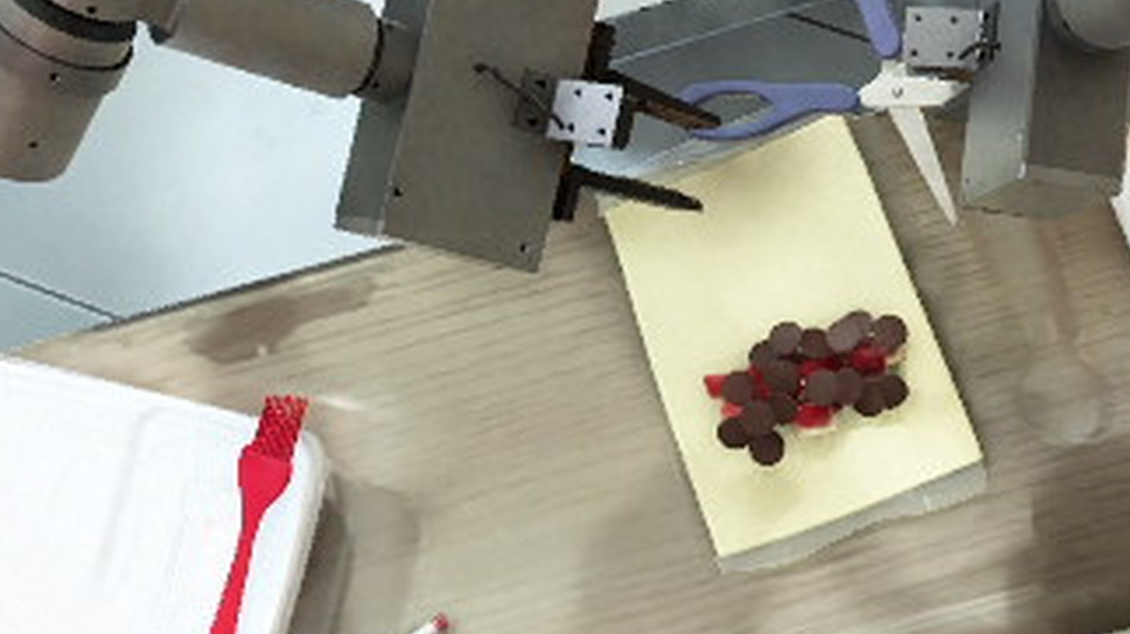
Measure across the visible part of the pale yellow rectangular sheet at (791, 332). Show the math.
Physical size ≈ 16.3 cm
Opposite edges: (658, 380), (912, 289)
Size in the image = √((912 − 658)² + (380 − 289)²) = 270 px
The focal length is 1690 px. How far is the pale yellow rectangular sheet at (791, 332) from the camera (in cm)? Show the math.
Distance = focal length × physical size ÷ size in the image = 1690 × 16.3 ÷ 270 = 102.0 cm
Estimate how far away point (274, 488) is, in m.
0.974
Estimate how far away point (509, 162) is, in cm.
75.2
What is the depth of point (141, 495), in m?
0.987
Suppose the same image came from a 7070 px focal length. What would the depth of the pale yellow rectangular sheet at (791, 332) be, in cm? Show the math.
Distance = focal length × physical size ÷ size in the image = 7070 × 16.3 ÷ 270 = 426.8 cm
